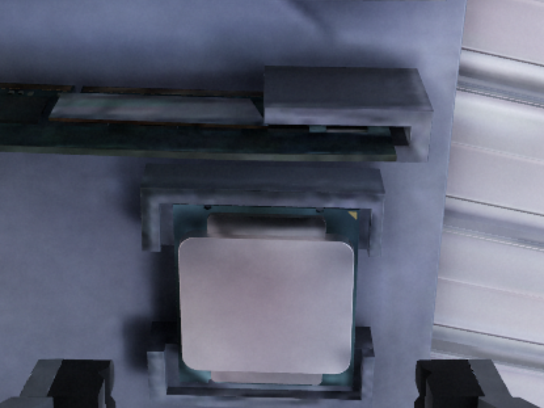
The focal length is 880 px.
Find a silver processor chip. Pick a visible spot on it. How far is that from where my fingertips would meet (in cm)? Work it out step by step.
Where the fingertips would meet: at (264, 388), depth ≈ 17.9 cm
Silver processor chip: at (291, 291), depth ≈ 21.4 cm
Ahead = object depth - fingertip depth = 21.4 - 17.9 = 3.5 cm
Right of the fingertips ≈ 0.7 cm
Down from the fingertips ≈ -1.2 cm
Total distance = √(ahead² + right² + down²) = √(3.5² + 0.7² + (-1.2)²) = 3.8 cm
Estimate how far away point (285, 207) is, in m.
0.208
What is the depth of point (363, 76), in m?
0.199
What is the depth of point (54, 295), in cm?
23.2
